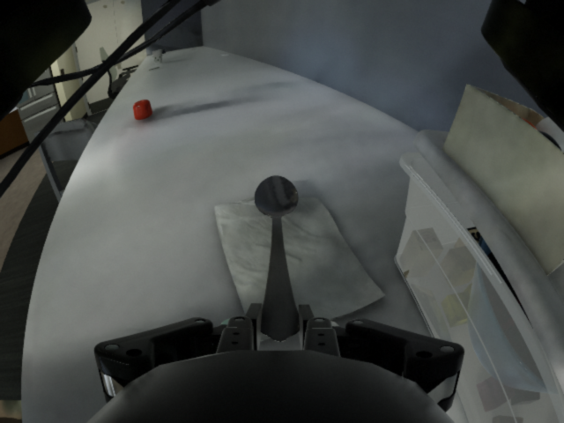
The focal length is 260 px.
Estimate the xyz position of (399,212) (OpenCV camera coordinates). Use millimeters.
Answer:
(155, 2, 320)

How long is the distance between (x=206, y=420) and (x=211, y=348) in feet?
0.34

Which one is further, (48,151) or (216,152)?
(48,151)

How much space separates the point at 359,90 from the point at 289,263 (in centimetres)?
64.0

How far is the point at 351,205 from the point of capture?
0.33 metres

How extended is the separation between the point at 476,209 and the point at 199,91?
2.885 feet

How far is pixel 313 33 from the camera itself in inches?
31.05

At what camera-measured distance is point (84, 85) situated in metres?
0.10

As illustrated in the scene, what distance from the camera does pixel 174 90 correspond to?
84.4 cm

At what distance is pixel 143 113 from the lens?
0.59 metres

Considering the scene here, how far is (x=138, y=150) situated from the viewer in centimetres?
46.3

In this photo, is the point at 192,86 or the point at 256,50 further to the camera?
the point at 256,50

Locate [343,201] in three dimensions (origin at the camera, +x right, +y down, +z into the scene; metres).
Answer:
(0.081, -0.013, 0.337)

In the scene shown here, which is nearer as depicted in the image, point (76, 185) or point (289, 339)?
point (289, 339)

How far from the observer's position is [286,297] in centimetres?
16.9

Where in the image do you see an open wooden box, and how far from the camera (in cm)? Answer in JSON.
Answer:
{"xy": [494, 152], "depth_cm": 13.2}

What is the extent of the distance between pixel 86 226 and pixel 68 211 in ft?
0.25

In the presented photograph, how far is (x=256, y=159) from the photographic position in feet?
1.37
